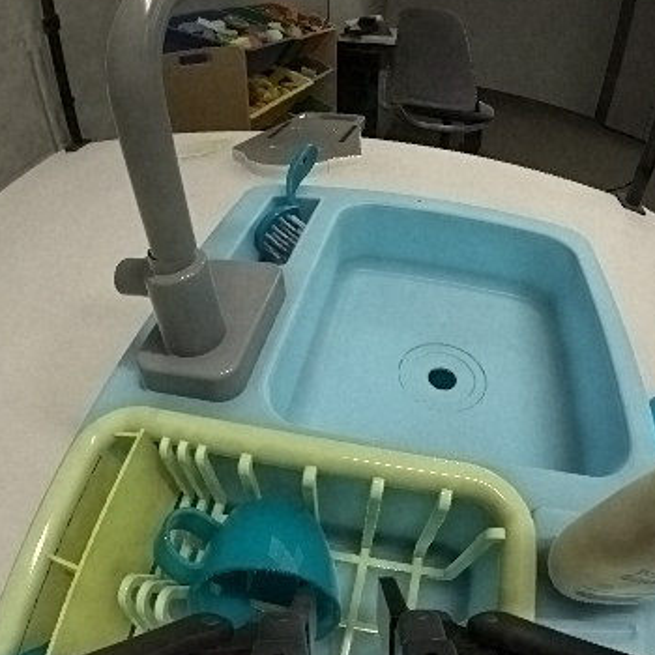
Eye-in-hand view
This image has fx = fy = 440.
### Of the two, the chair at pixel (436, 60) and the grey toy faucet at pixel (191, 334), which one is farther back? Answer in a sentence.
The chair lies farther out.

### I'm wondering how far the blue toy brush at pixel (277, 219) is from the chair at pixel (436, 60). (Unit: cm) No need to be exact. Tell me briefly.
Roughly 173 centimeters.

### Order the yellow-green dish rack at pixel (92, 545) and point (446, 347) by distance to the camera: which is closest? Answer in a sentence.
The yellow-green dish rack at pixel (92, 545) is nearer.

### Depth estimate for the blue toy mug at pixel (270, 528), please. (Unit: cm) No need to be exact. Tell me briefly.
Roughly 14 centimeters from the viewpoint.

